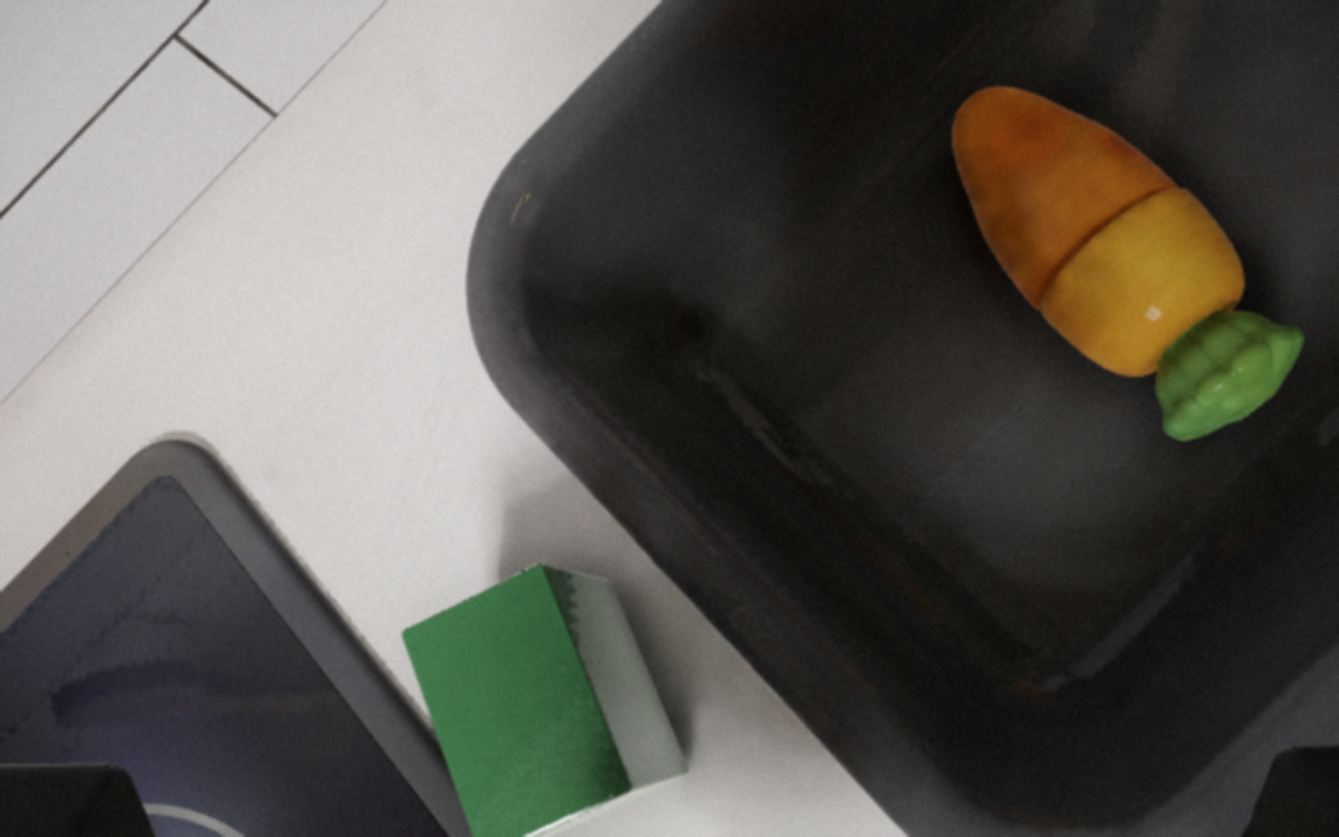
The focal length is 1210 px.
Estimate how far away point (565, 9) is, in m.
0.252
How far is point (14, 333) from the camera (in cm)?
25.7
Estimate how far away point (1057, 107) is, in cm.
25.7
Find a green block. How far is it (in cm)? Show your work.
Position in the image: (522, 703)
Edge pixels: (491, 587), (587, 819)
Size in the image = √((587 − 491)² + (819 − 587)²) = 251 px
True size ≈ 3.8 cm
Distance from the camera = focal length × true size / size in the image = 1210 × 3.8 / 251 = 18.3 cm
